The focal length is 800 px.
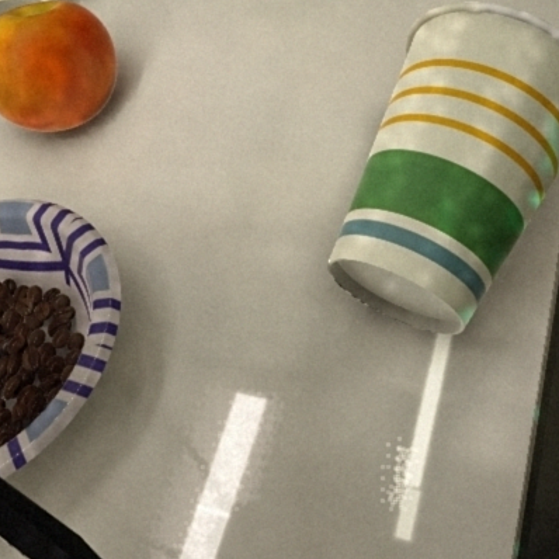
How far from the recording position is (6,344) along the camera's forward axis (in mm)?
377

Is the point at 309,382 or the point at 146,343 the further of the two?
the point at 146,343

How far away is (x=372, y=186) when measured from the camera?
1.025 ft

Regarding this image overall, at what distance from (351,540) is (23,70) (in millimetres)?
289

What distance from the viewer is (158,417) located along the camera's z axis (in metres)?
0.350

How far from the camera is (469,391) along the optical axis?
1.063 ft

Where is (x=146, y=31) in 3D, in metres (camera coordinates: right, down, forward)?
(-0.083, -0.155, 0.495)

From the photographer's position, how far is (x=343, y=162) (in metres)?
0.402

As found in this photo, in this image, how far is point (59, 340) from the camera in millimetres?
373

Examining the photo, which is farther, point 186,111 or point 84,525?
point 186,111

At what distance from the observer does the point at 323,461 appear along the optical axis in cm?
32.3

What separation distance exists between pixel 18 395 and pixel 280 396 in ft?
0.399

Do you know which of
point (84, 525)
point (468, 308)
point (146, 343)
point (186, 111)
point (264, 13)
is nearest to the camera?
point (468, 308)

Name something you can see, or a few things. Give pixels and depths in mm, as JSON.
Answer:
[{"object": "apple", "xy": [58, 58], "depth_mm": 422}, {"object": "paper cup", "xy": [443, 149], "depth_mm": 301}]

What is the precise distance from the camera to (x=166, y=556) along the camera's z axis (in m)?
0.317

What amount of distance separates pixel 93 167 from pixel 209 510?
209mm

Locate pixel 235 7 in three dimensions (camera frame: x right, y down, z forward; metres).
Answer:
(-0.027, -0.167, 0.487)

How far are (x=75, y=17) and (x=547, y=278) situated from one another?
0.281 meters
